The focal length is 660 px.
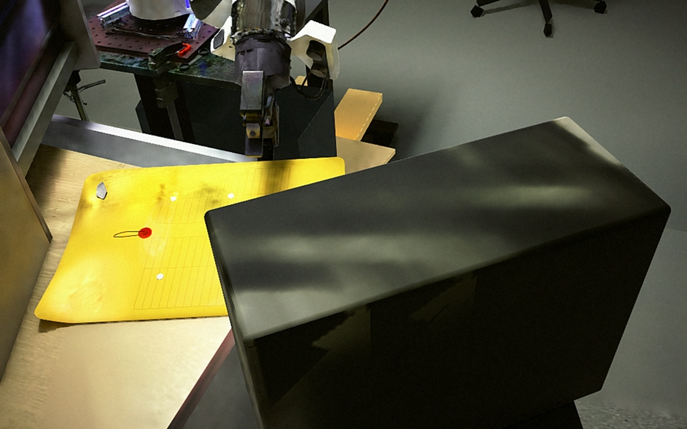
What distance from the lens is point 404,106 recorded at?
2.656 meters

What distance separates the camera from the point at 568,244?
281 mm

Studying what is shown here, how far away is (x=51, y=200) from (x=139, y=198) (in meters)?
0.153

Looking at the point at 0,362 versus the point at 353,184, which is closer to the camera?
the point at 353,184

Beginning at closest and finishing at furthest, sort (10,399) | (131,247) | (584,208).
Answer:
1. (584,208)
2. (10,399)
3. (131,247)

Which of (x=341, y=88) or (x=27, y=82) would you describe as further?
(x=341, y=88)

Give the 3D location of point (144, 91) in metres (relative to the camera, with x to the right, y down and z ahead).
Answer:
(-0.438, -0.271, 1.453)

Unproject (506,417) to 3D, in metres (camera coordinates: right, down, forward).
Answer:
(0.090, 0.113, 0.366)

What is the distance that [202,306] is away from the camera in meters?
0.755

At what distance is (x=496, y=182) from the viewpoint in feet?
1.016

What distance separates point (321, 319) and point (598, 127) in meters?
2.470

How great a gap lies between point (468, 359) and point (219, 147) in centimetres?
161.5

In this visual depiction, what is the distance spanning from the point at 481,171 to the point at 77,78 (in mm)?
1273

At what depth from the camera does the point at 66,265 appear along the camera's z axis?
80.5 centimetres

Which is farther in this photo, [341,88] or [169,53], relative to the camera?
[341,88]

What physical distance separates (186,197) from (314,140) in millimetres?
1016

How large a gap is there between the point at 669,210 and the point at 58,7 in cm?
98.6

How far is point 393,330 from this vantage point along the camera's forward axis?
0.904 ft

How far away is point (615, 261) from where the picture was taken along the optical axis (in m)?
0.303

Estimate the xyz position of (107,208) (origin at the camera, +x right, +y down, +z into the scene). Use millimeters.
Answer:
(-304, -8, 847)

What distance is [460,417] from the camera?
0.347 meters

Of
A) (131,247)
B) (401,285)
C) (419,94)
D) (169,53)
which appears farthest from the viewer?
(419,94)

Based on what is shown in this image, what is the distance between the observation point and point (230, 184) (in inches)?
34.42
